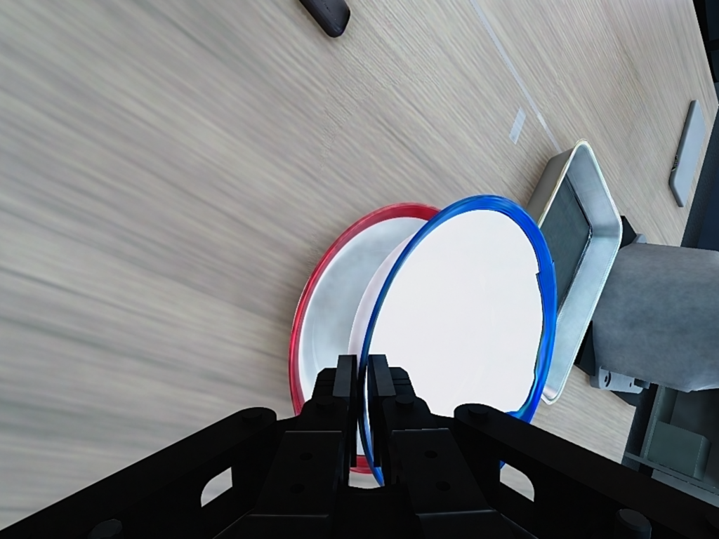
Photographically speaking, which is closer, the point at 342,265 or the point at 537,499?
the point at 537,499

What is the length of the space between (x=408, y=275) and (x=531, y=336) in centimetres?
9.1

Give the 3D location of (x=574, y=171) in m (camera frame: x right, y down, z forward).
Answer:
(0.189, -0.086, 0.357)

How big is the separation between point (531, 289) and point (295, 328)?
13.5 centimetres

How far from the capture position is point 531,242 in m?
0.209

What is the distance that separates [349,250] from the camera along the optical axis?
214 millimetres

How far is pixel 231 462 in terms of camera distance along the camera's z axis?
0.090m

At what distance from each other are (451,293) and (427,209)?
46mm

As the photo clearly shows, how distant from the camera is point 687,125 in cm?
55.2

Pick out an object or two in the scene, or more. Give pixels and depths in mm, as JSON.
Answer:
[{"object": "grey rectangular slab", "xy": [678, 172], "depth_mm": 542}, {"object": "grey tray", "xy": [590, 187], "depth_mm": 365}]

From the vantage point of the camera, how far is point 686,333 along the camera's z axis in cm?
36.8

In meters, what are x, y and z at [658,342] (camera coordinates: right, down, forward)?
(0.283, 0.069, 0.386)

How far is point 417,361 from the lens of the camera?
208 mm

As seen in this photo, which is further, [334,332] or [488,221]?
[334,332]

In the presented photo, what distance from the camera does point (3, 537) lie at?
64mm

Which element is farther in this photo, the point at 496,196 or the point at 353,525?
the point at 496,196

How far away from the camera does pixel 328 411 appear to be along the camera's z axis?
105mm

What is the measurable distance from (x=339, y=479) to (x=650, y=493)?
0.189ft
